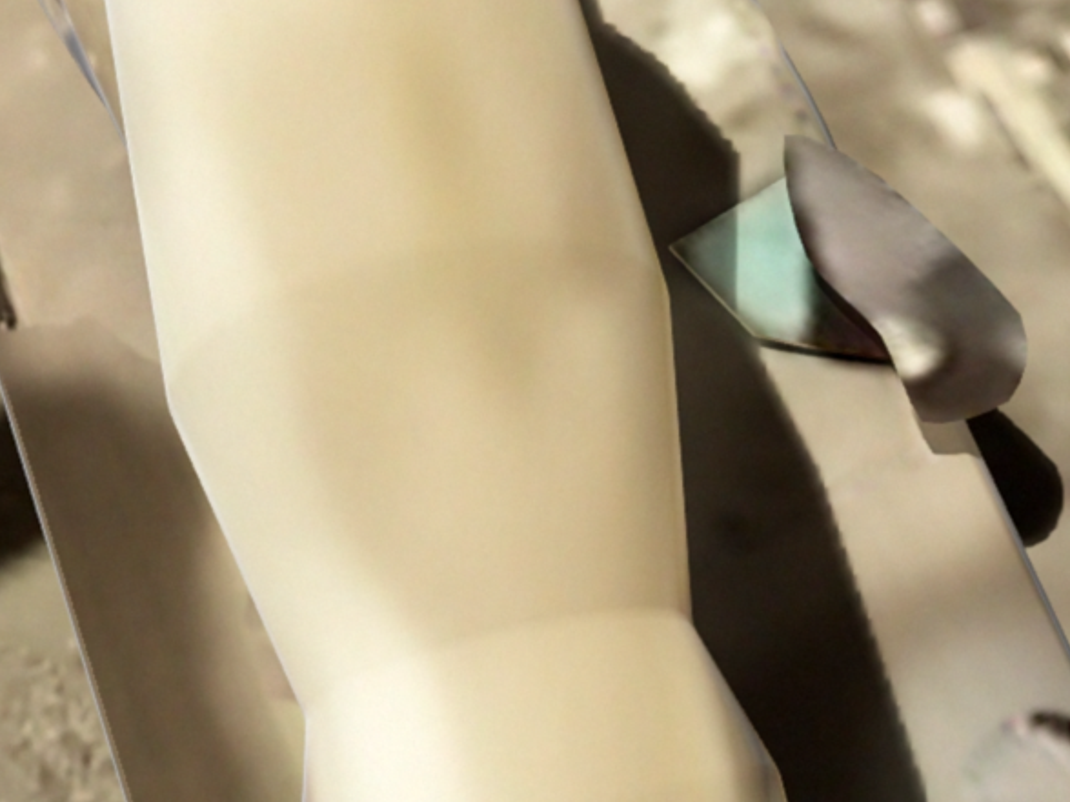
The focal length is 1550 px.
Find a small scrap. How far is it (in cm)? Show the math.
Position in the image: (856, 259)
Opposite edges: (753, 195), (985, 412)
Size in the image = √((985 - 753)² + (412 - 195)²) = 318 px
Real size ≈ 4.3 cm
Distance from the camera = focal length · real size / size in the image = 1550 · 4.3 / 318 = 21.0 cm
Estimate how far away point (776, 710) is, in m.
0.195
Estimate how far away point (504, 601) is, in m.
0.095
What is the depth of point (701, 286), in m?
0.210
